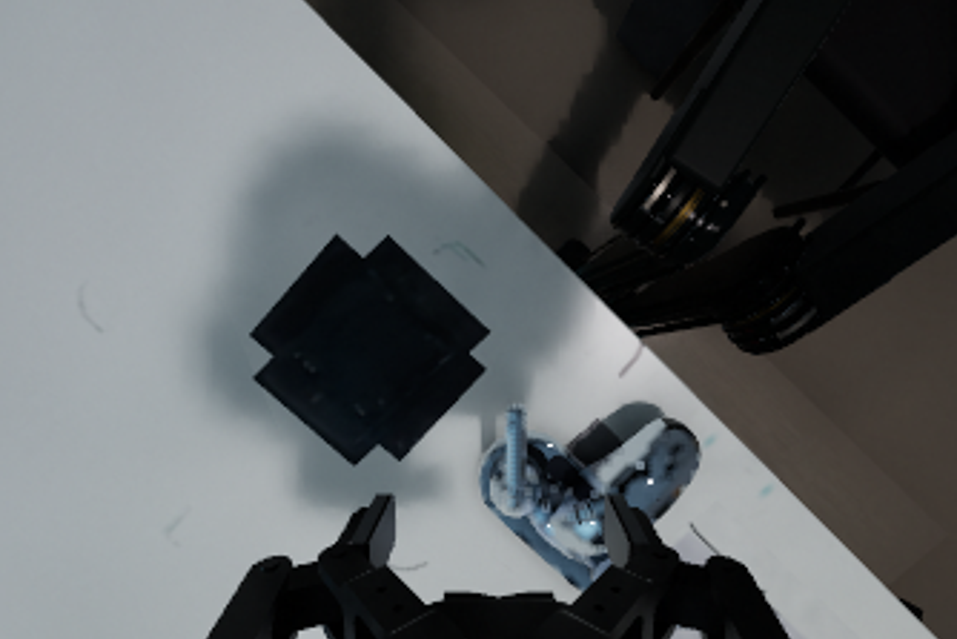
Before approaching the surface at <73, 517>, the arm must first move 318 millimeters left and 84 millimeters down.
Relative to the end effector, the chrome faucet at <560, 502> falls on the right.
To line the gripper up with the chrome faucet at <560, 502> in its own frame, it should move 39 millimeters right and 54 millimeters down.
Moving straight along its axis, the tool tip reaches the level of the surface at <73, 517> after 140 millimeters.
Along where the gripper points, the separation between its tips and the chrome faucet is 105 millimeters.
